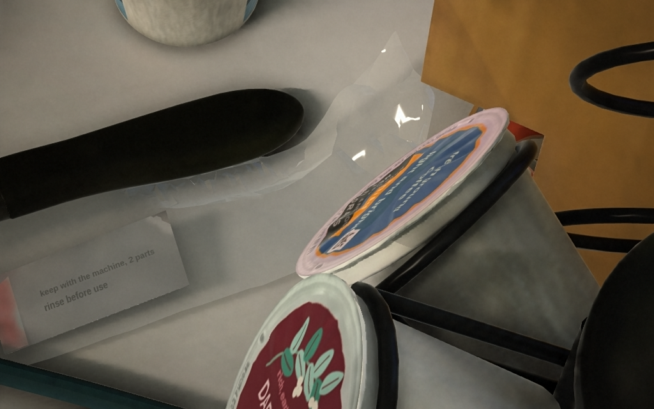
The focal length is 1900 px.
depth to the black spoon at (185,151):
67.2 cm.
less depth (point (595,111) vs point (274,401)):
Point (274,401).
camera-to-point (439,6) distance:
53.0 cm.
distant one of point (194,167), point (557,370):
Point (194,167).
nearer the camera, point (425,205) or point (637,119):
Point (425,205).
